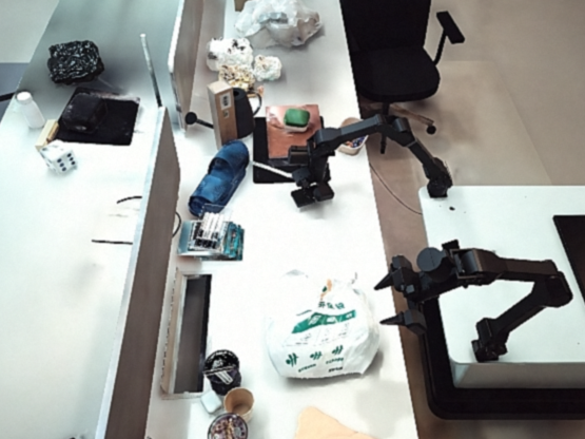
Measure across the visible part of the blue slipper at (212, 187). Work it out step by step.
Real size ≈ 11.7 cm
Edge pixels: (201, 180), (229, 199)
Apparent size = sqrt((229 - 201)^2 + (199 - 180)^2) = 34 px
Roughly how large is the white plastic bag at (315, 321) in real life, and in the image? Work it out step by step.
Real size ≈ 30.2 cm
Edge pixels: (265, 327), (373, 316)
Apparent size = sqrt((373 - 265)^2 + (327 - 316)^2) = 109 px
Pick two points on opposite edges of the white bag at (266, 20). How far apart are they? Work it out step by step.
Real size ≈ 41.5 cm
Edge pixels: (234, 23), (319, 17)
Apparent size = sqrt((319 - 234)^2 + (23 - 17)^2) = 85 px
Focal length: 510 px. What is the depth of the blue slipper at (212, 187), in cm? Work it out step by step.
Distance = focal length * real size / apparent size = 510 * 11.7 / 34 = 175.5 cm
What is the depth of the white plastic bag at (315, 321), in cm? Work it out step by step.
Distance = focal length * real size / apparent size = 510 * 30.2 / 109 = 141.3 cm
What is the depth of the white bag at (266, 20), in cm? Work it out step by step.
Distance = focal length * real size / apparent size = 510 * 41.5 / 85 = 249.0 cm
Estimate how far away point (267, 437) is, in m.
1.32
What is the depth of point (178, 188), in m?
1.80
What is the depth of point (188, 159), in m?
1.93
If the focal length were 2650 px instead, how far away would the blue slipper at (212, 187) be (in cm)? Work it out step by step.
Distance = focal length * real size / apparent size = 2650 * 11.7 / 34 = 911.9 cm
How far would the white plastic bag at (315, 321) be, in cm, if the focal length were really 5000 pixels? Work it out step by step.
Distance = focal length * real size / apparent size = 5000 * 30.2 / 109 = 1385.3 cm
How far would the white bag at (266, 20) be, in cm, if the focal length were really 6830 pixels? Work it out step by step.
Distance = focal length * real size / apparent size = 6830 * 41.5 / 85 = 3334.6 cm
